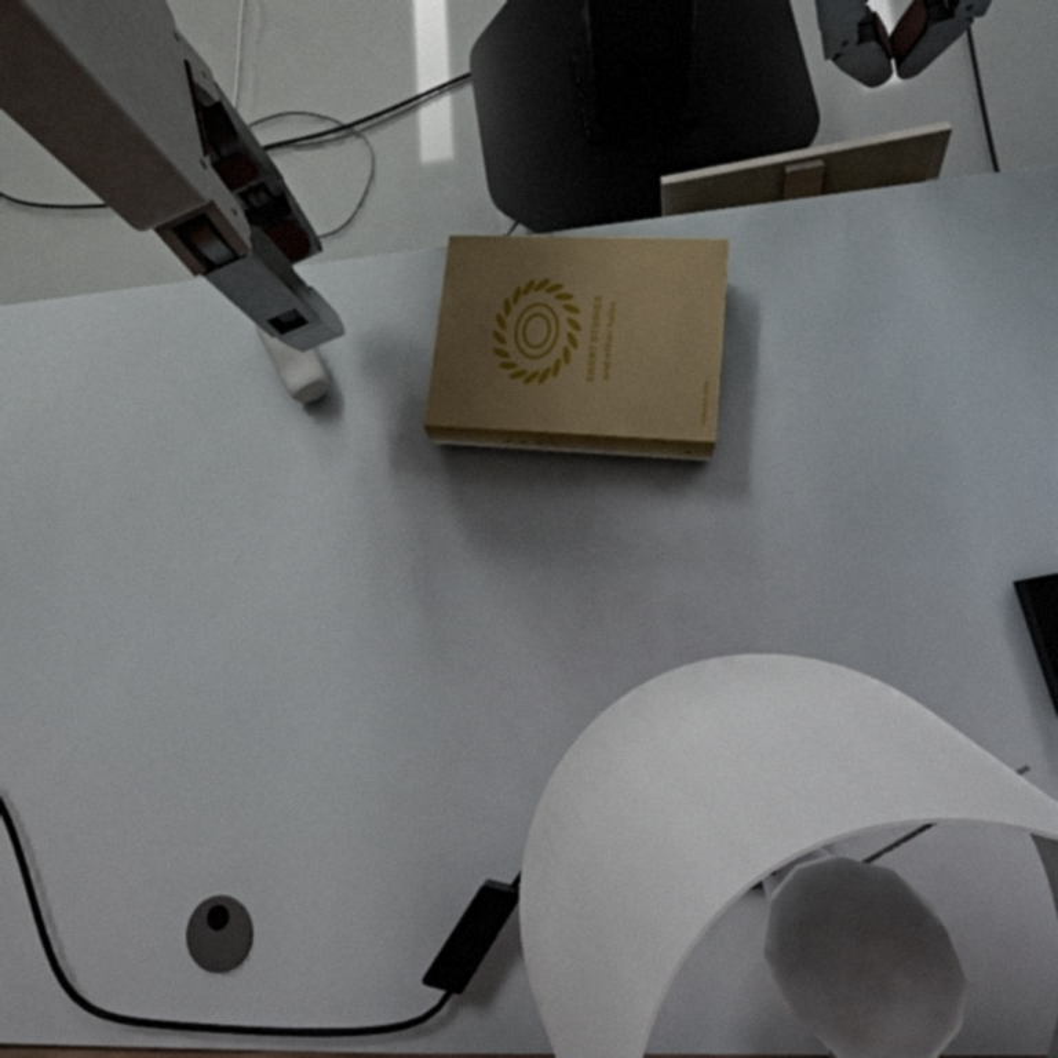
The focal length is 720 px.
> Find the true width of the tan hardcover book.
1) 8.4 centimetres
2) 21.2 centimetres
3) 5.3 centimetres
4) 13.3 centimetres
2
> What's the camera's distance to the table lamp located at [853, 956]?
1) 20.9 centimetres
2) 12.9 centimetres
1
